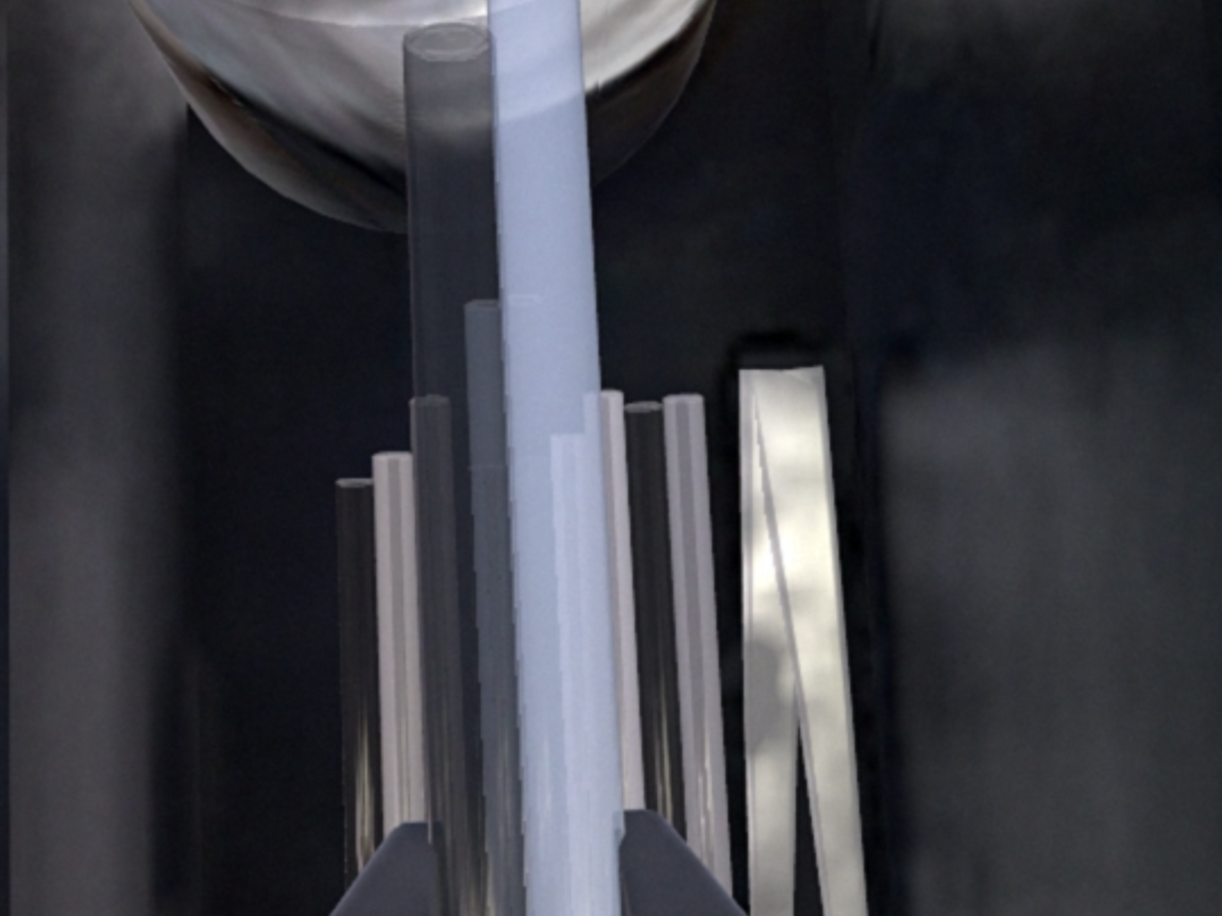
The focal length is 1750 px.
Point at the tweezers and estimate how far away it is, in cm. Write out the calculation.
Location: (799, 475)
Endpoints: (743, 655), (845, 649)
Size in the image = sqrt((845 - 743)^2 + (655 - 649)^2) = 102 px
True size: about 1.5 cm
Depth = focal length * true size / size in the image = 1750 * 1.5 / 102 = 25.7 cm
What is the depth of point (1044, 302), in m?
0.17
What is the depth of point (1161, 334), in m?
0.14
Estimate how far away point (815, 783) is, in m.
0.26
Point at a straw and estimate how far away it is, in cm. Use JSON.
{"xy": [547, 137], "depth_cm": 11.2}
